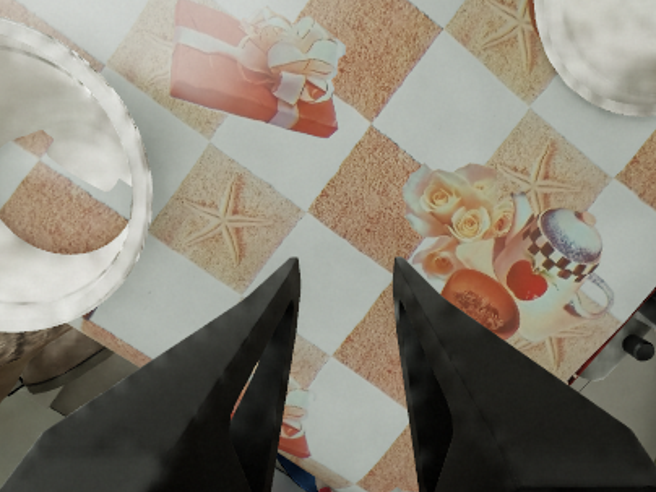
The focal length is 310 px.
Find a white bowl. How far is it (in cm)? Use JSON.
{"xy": [20, 82], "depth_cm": 15.6}
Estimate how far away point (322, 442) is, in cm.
20.1
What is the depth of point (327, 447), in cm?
20.1
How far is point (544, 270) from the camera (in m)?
0.19
